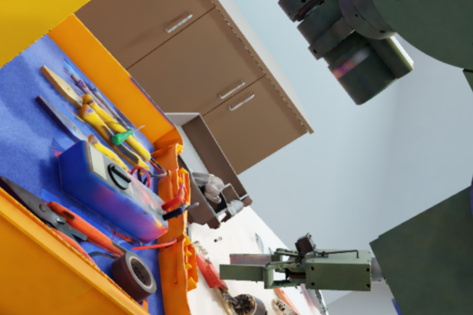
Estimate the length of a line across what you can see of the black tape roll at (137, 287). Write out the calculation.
Actual span ~ 5.2 cm
Opposite edges: (119, 256), (147, 297)
Span in the image = sqrt((147 - 119)**2 + (297 - 256)**2) = 50 px
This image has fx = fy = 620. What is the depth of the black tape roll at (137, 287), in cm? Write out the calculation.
Distance = focal length * actual span / span in the image = 620 * 5.2 / 50 = 64.5 cm
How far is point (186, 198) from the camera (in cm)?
82.1
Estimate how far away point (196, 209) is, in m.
1.012
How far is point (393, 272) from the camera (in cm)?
51.9
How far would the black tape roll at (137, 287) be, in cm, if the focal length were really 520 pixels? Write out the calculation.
Distance = focal length * actual span / span in the image = 520 * 5.2 / 50 = 54.1 cm
